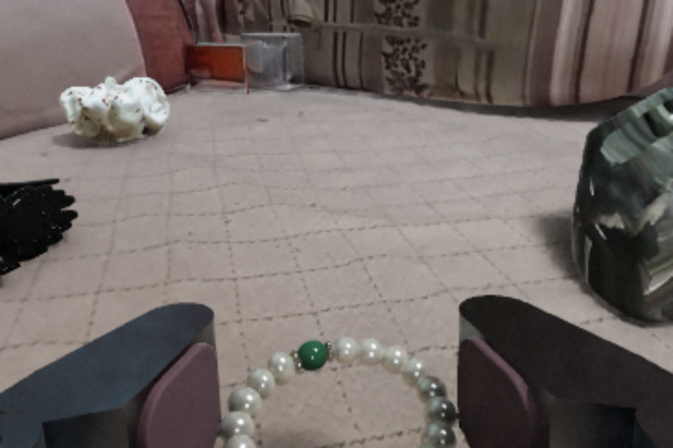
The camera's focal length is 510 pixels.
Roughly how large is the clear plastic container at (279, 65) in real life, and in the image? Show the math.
Real size ≈ 15.5 cm
Edge pixels: (188, 66), (302, 61)
Size in pixels = √((302 - 188)² + (66 - 61)²) = 114 px
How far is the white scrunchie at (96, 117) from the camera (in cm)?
43.1
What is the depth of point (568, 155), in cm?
42.6
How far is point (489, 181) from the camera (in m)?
0.376
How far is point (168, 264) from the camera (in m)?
0.277
